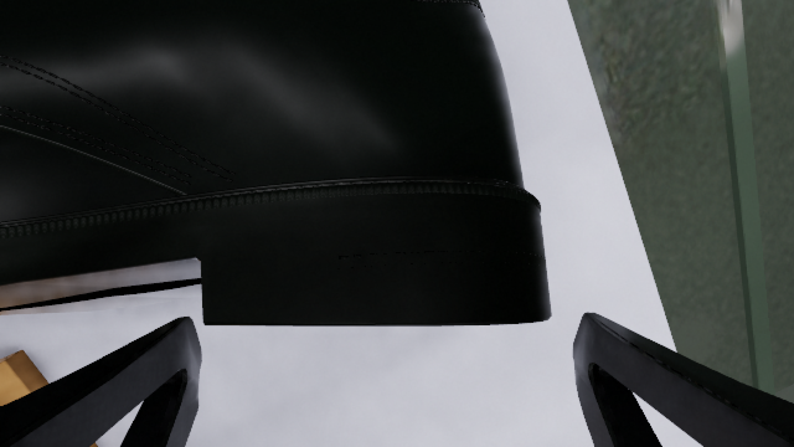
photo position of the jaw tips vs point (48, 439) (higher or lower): higher
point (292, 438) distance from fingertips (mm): 141
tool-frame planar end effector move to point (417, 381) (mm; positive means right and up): +16, -95
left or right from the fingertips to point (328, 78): left
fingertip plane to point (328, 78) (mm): 14
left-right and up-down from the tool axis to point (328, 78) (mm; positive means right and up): -12, +59
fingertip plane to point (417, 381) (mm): 66
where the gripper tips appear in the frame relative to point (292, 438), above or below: above
